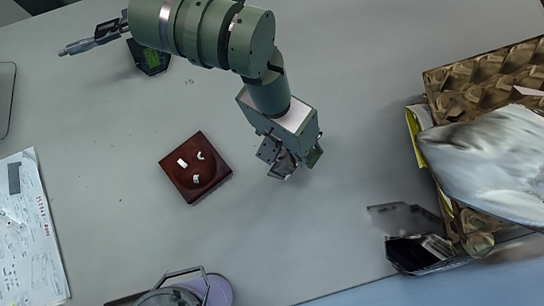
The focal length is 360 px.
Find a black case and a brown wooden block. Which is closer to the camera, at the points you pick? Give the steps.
Black case: pixel (421, 256), depth ≈ 59.5 cm
Brown wooden block: pixel (209, 178), depth ≈ 68.1 cm
Compare the depths: 59.5 < 68.1
Closer to the camera: black case
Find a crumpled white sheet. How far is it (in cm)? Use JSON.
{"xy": [483, 156], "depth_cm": 47.2}
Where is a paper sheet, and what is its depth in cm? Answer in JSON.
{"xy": [5, 225], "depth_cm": 71.7}
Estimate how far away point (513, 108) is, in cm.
48.8
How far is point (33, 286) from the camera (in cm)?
69.3
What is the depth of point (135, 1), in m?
0.300
